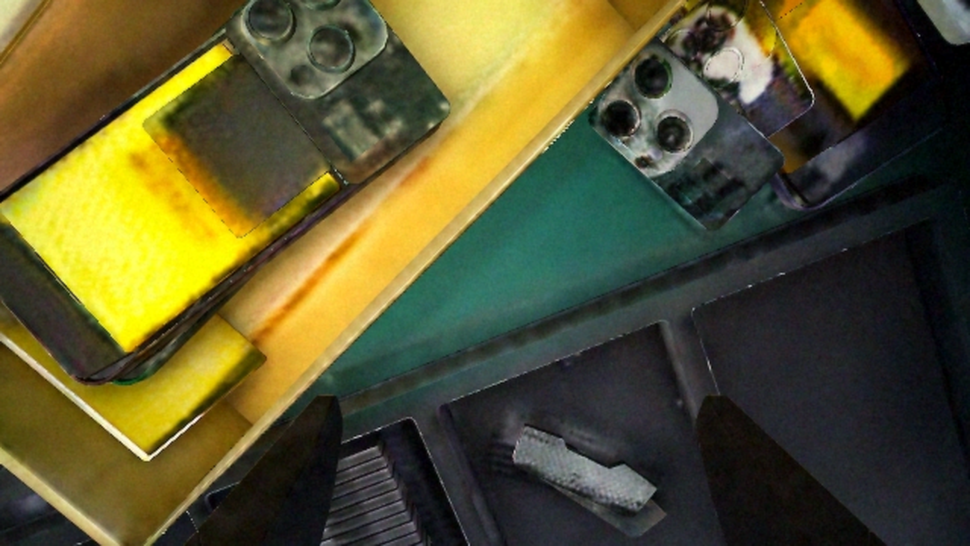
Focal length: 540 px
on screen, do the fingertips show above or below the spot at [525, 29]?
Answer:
In the picture, the fingertips are below the spot at [525, 29].
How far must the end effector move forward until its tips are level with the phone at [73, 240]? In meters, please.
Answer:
The phone at [73, 240] is 0.072 m ahead.
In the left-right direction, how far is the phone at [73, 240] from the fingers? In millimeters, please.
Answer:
It comes to 142 mm left.
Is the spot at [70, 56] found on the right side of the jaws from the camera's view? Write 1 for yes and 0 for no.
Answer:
0
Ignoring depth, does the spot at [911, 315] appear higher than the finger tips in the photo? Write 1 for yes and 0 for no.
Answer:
1.
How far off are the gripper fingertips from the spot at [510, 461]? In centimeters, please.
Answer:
Close to 13.2 cm.
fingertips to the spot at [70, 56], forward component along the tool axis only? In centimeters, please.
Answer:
Approximately 9.3 cm.
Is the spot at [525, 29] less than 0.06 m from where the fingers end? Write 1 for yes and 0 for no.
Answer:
0
